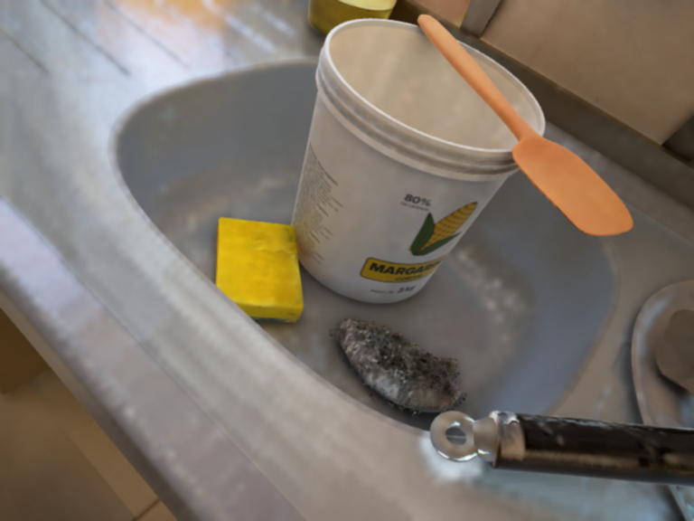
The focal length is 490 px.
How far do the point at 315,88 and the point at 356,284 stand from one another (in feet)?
0.758

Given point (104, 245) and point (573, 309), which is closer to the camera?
point (104, 245)

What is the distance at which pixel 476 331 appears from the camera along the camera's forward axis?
489mm

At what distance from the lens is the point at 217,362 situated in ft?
0.815

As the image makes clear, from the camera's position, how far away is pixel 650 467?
0.233 m

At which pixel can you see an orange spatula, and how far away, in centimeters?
[563,187], 32.4 centimeters

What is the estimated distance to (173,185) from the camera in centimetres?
46.2

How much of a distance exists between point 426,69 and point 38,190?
34.6 cm

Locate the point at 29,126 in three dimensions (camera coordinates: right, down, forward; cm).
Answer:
(-21.0, -8.9, 32.4)

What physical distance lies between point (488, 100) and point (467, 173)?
7.2cm

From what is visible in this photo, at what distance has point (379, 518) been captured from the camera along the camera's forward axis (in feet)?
0.718

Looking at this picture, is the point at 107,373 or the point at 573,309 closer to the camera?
the point at 107,373

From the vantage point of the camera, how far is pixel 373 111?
326mm

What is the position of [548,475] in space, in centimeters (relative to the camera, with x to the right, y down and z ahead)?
(10.7, 11.3, 25.8)

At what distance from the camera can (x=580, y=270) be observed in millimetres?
455

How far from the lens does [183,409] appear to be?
0.224 m

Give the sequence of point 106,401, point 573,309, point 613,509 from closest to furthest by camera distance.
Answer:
point 106,401 < point 613,509 < point 573,309

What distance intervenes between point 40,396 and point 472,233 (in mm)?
1049
